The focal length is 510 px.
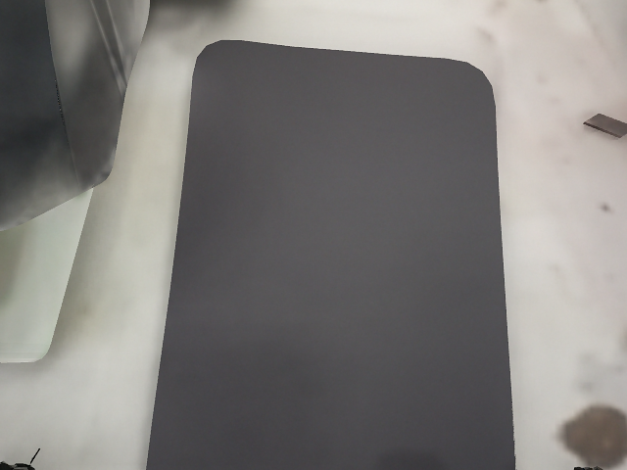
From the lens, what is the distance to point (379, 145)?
0.404ft

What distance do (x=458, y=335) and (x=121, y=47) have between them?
9.0 cm

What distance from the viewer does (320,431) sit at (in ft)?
0.353

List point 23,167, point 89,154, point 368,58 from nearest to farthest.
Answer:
point 23,167 → point 89,154 → point 368,58

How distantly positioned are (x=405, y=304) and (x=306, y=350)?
0.024m

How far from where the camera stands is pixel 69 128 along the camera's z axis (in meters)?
0.078

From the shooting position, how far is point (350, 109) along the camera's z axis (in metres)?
0.125

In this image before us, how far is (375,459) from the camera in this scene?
0.106 m

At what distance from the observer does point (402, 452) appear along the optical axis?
0.106 m

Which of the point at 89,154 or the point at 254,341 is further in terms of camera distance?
the point at 254,341

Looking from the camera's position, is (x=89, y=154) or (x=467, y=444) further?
(x=467, y=444)

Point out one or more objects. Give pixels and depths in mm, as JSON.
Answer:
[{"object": "dark chip", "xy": [614, 129], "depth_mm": 124}]

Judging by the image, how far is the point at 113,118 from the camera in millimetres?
93

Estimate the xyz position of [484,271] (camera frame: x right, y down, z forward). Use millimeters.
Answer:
(38, 8, 115)

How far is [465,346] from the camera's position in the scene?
11.1 cm

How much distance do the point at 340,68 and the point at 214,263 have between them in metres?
0.058

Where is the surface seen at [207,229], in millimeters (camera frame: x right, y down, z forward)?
(-25, -1, 119)

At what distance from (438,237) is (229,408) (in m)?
0.060
